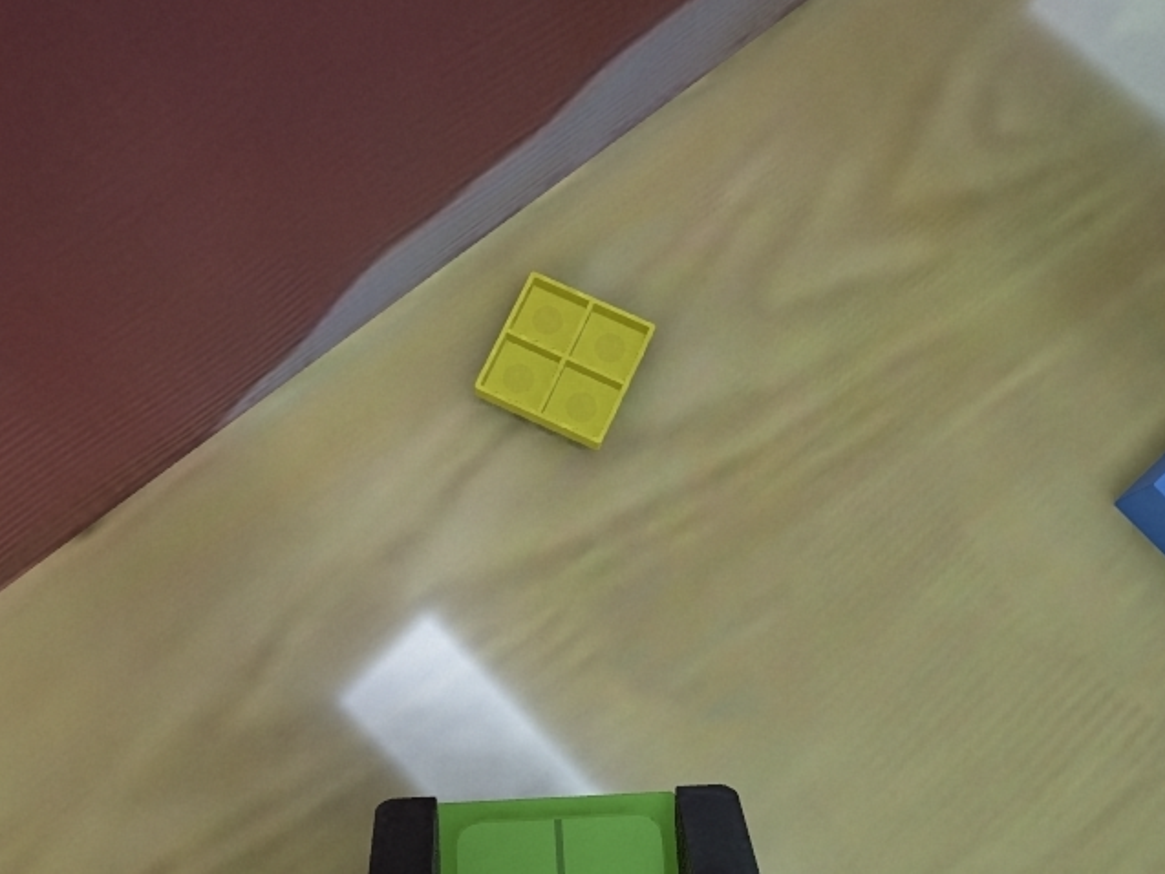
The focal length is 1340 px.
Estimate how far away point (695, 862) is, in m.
0.159
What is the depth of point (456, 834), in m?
0.173
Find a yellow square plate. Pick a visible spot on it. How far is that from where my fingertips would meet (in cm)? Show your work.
Where the fingertips would meet: pixel (558, 860), depth ≈ 17.2 cm
Yellow square plate: pixel (542, 342), depth ≈ 31.2 cm
Ahead = object depth - fingertip depth = 31.2 - 17.2 = 14.0 cm
Right of the fingertips ≈ 0.1 cm
Down from the fingertips ≈ -7.6 cm
Total distance = √(ahead² + right² + down²) = √(14.0² + 0.1² + (-7.6)²) = 15.9 cm
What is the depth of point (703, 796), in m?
0.170
